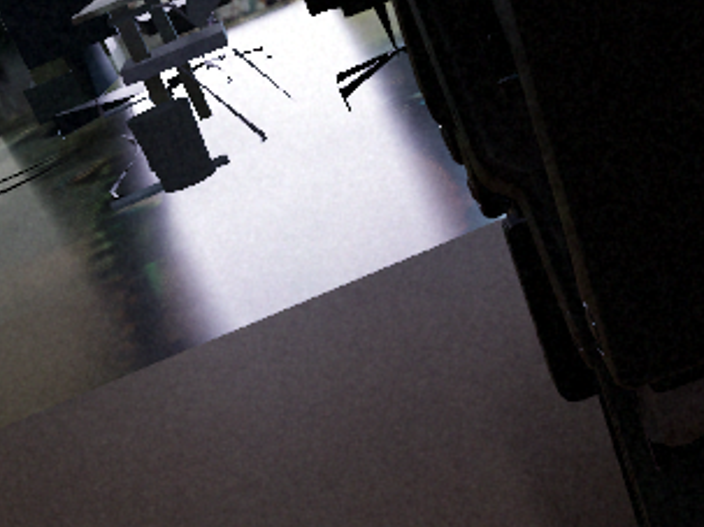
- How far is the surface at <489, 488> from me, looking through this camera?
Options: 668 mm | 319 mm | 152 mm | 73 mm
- 319 mm
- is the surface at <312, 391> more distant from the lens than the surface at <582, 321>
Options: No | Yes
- Yes
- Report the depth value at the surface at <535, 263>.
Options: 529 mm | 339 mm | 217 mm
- 217 mm
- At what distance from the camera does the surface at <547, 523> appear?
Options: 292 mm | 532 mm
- 292 mm
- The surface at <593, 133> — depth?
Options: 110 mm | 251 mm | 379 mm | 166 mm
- 110 mm
